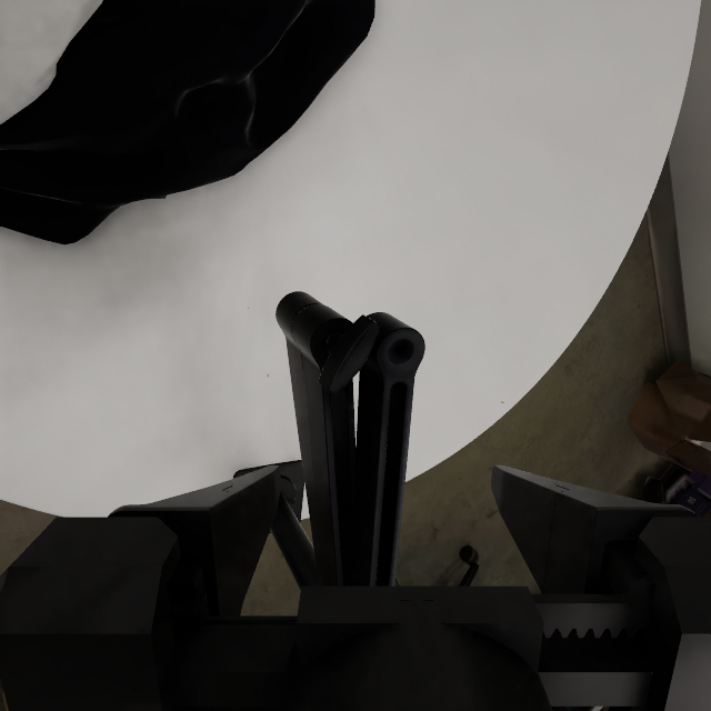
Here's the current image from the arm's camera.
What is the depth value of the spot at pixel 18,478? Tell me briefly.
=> About 414 mm.
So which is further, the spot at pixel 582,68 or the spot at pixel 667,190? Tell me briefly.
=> The spot at pixel 667,190 is further away.
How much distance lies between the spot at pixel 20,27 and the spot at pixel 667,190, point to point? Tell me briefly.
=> Close to 1844 mm.
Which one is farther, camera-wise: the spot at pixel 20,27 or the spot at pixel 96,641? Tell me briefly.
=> The spot at pixel 20,27 is the farther one.
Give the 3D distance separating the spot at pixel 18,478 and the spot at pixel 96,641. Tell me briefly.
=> Straight line: 380 mm.
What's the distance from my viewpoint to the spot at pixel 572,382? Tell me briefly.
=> It's roughly 1893 mm from the lens.
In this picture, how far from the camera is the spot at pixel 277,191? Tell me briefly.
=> Somewhere near 426 mm.
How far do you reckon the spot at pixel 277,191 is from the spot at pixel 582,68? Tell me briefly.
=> About 352 mm.
